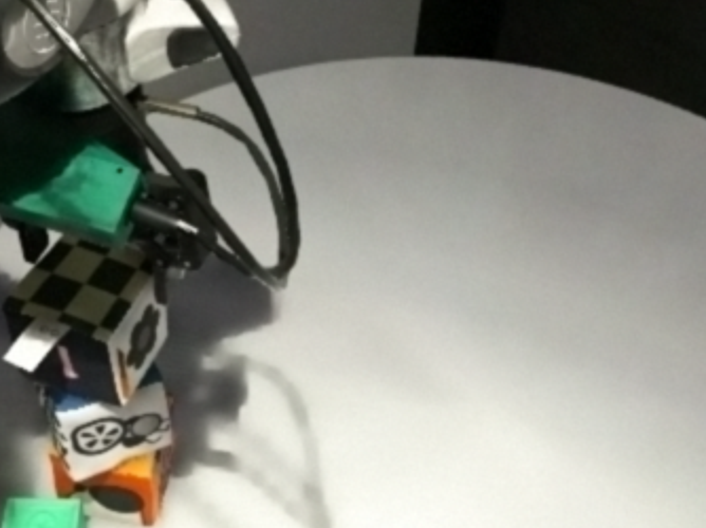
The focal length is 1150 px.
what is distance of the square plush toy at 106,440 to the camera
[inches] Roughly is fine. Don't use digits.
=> Thirty-two inches
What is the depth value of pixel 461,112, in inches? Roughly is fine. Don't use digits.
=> Fifty-one inches
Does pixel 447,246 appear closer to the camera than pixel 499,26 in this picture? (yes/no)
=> Yes
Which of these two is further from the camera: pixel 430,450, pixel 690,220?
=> Pixel 690,220
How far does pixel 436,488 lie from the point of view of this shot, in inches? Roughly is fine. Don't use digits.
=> Thirty-seven inches
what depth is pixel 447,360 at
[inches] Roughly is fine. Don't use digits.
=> Forty-one inches
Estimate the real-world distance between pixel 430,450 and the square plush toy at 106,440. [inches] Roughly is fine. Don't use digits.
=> Eleven inches
